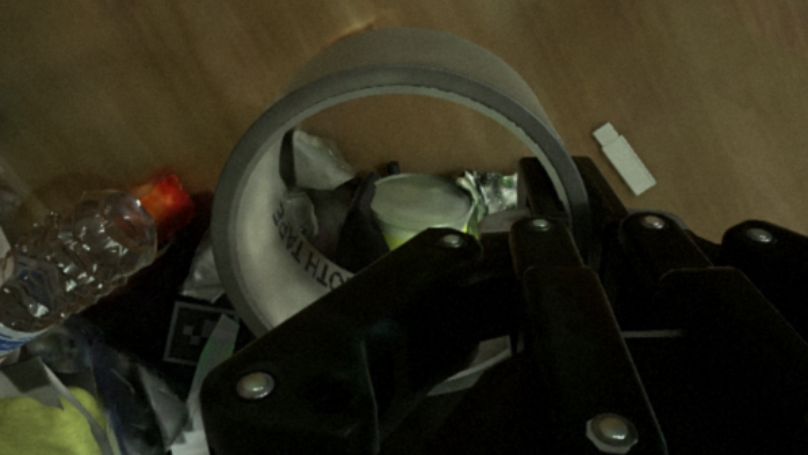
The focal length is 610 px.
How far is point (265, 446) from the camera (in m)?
0.077
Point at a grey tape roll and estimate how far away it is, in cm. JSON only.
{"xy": [279, 275], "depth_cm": 16.5}
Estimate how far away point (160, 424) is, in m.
0.435
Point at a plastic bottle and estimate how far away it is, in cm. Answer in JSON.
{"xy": [71, 248], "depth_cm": 36.8}
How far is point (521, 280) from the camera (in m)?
0.103
